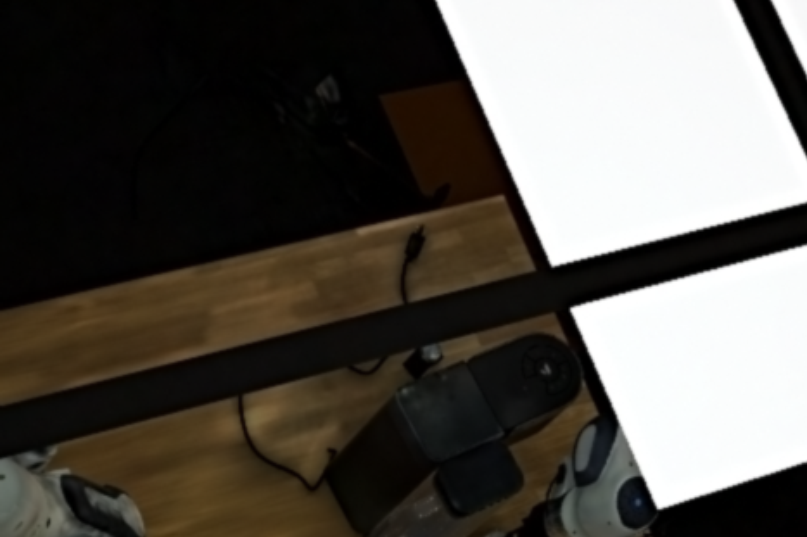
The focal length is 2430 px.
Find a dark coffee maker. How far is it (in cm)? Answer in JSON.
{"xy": [396, 460], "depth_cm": 338.1}
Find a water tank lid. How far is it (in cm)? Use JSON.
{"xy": [476, 492], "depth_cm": 331.9}
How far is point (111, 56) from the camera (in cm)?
455.9
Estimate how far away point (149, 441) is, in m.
3.49
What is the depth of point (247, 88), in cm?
465.5
